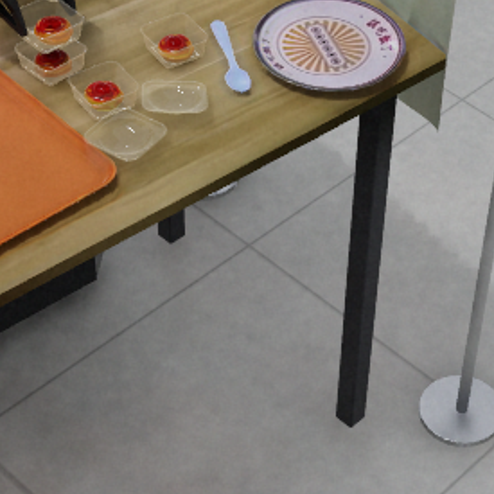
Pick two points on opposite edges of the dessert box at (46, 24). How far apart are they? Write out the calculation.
Real size: about 6.5 cm
Opposite edges: (28, 32), (77, 12)
Apparent size = sqrt((77 - 28)^2 + (32 - 12)^2) = 53 px
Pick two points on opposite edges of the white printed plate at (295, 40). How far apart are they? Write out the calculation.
Real size: about 19.8 cm
Opposite edges: (251, 43), (405, 43)
Apparent size = 405 - 251 = 154 px
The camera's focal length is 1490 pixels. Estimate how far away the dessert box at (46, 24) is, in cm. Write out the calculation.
Depth = focal length * real size / apparent size = 1490 * 6.5 / 53 = 182.7 cm
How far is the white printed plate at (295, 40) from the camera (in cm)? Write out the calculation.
Depth = focal length * real size / apparent size = 1490 * 19.8 / 154 = 191.6 cm
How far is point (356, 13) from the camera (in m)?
1.986
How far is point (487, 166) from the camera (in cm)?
291.6
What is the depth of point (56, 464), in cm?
230.6
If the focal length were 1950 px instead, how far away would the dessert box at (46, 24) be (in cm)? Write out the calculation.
Depth = focal length * real size / apparent size = 1950 * 6.5 / 53 = 239.2 cm
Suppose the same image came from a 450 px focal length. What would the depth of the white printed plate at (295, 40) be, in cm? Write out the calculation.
Depth = focal length * real size / apparent size = 450 * 19.8 / 154 = 57.9 cm
